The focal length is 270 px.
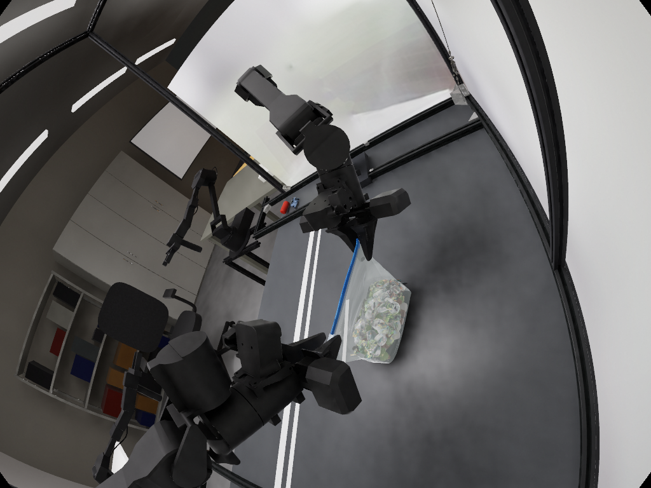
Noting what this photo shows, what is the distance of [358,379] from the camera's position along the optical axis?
0.466 metres

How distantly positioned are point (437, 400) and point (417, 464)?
0.359 feet

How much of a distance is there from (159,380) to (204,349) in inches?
2.13

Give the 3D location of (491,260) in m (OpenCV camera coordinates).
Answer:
(0.286, 0.029, 0.411)

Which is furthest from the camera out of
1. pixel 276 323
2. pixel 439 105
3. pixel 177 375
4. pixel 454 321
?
pixel 439 105

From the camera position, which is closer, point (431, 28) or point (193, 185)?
point (431, 28)

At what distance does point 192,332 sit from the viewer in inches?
9.57

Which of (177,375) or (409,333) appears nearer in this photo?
(177,375)

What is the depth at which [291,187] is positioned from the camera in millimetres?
1050

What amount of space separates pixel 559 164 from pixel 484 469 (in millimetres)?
391

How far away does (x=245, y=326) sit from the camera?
27.2 cm

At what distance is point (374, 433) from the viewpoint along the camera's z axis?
38.3 cm

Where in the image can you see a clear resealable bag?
(376, 329)

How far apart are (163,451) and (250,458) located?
1.563 feet

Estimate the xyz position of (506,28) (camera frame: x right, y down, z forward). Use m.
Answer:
(0.120, -0.143, 0.113)

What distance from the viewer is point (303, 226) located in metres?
0.466

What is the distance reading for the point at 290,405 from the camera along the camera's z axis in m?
0.528

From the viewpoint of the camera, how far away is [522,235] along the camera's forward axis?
1.274 ft
